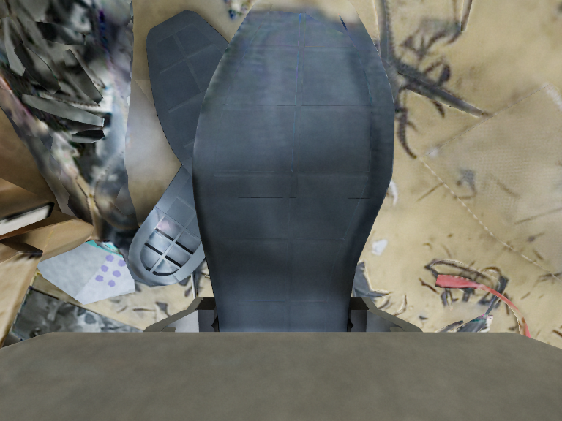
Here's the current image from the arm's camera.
i need the depth for the spot at pixel (236, 56)
[millimeters] Digits only.
129

Less than 80 millimeters between the lens and the dark grey shoe sole at pixel (317, 105)? Reply YES or NO.
NO.

Looking at this photo, what's the depth of the spot at pixel (470, 43) in millimeters? Digits only.
228

Measured from the camera, is the spot at pixel (472, 131) farther than the spot at pixel (319, 343)? Reply YES or NO.
YES.

Distance from camera to the red strip at pixel (448, 283): does it exceed 630 millimeters? Reply YES or NO.
NO.

Could you figure out which of the spot at pixel (72, 110) and the spot at pixel (560, 248) is farther away?
spot at pixel (560, 248)

Tell me how far into the scene the spot at pixel (454, 192) sits, measured from the camera. [millimeters] Digits only.
256

How far apart, point to point, are the spot at pixel (472, 131) and the dark grey shoe sole at pixel (317, 105) in millimeters? Digits only.
207

